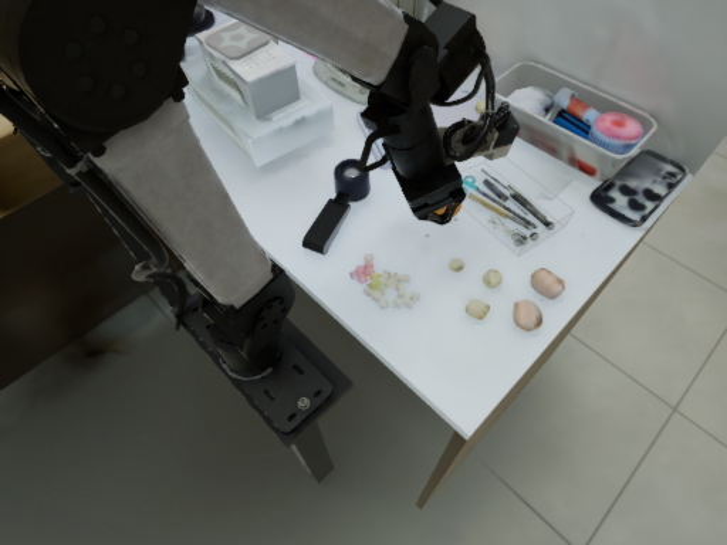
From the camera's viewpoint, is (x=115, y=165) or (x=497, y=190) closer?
(x=115, y=165)

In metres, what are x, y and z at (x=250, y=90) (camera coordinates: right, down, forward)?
(-0.155, -0.251, 0.628)

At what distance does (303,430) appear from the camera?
0.47 metres

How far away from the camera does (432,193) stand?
50.3 cm

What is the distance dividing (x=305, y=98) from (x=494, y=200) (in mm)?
322

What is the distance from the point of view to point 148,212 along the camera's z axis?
27.7 centimetres

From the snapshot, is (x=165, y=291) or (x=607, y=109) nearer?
(x=607, y=109)

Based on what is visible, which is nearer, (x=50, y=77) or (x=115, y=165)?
(x=50, y=77)

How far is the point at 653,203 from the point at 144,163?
0.67 m

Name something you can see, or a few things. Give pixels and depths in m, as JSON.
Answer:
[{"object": "white electric box", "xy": [256, 95], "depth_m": 0.640}, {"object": "clear tool organizer", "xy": [489, 220], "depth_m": 0.615}, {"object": "black rimmed tray", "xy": [642, 199], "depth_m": 0.653}]

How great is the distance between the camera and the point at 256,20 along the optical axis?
0.25 meters

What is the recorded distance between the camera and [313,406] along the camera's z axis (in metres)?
0.47

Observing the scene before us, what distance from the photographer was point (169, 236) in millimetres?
300

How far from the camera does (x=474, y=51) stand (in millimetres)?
443

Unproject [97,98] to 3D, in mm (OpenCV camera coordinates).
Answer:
(-113, -74, 193)

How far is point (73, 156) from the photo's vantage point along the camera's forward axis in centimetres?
23.9

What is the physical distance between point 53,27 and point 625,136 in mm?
691

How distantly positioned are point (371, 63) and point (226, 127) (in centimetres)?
43.7
